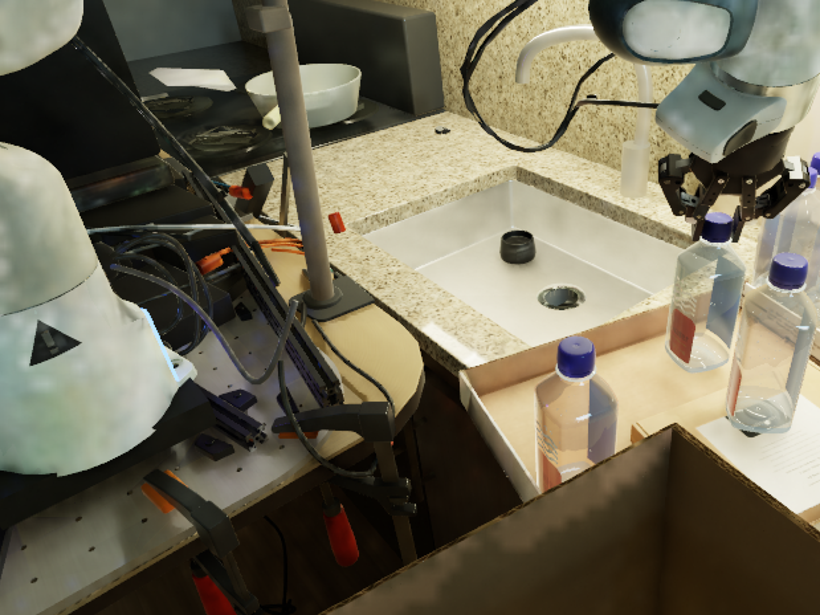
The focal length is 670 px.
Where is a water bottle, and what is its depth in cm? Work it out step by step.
Location: (694, 285)
Edges: (670, 300), (739, 310)
Size in pixels = sqrt((739 - 670)^2 + (310 - 300)^2) = 70 px
Actual size ≈ 7.3 cm
Depth = focal length * actual size / size in pixels = 670 * 7.3 / 70 = 69.9 cm
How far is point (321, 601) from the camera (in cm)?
150.2
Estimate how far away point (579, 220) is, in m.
1.261
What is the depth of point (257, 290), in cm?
76.8
